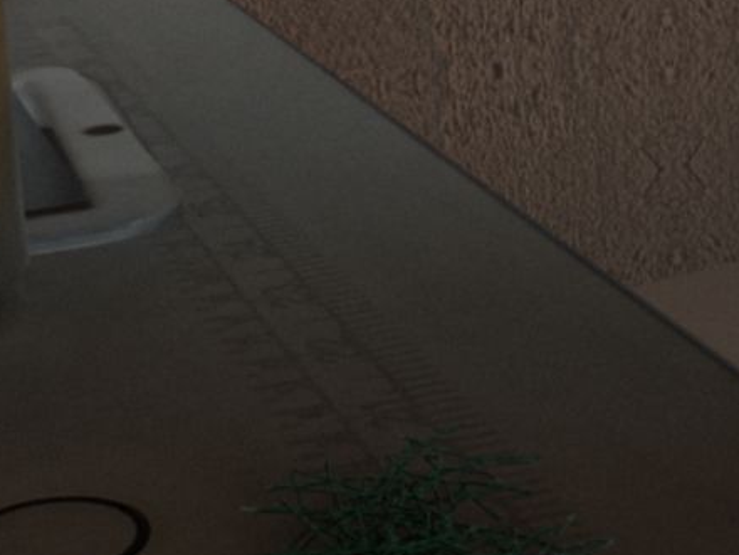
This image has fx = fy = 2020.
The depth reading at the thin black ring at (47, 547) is 23.7 cm.
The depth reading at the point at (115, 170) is 38.0 cm.
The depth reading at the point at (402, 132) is 40.0 cm.
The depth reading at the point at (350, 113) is 41.6 cm.
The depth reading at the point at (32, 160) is 43.4 cm.
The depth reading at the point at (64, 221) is 35.2 cm.
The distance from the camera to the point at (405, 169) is 37.5 cm.
